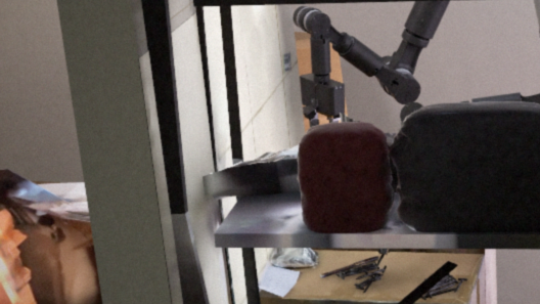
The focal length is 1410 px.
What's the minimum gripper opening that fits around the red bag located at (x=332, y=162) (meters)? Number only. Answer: 0.15
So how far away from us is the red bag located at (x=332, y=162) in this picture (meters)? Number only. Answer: 2.28
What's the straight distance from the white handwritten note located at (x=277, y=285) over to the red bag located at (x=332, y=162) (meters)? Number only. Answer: 0.69
